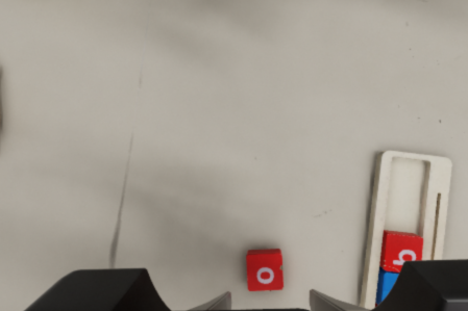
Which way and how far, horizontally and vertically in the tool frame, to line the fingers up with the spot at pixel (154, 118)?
107 mm left; 117 mm up
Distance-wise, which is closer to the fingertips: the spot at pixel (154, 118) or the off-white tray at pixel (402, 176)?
off-white tray at pixel (402, 176)
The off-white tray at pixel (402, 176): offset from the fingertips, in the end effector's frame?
121 mm right; 66 mm up; 59 mm forward
